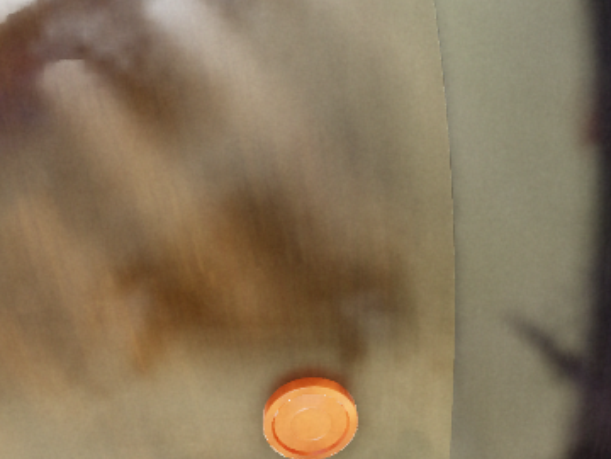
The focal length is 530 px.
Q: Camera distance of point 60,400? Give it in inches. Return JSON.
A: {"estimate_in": 6.2}
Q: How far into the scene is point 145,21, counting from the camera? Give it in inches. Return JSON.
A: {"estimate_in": 5.1}
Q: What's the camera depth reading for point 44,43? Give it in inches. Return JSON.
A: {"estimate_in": 5.0}
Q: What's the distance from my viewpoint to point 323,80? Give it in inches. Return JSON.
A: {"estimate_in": 5.4}
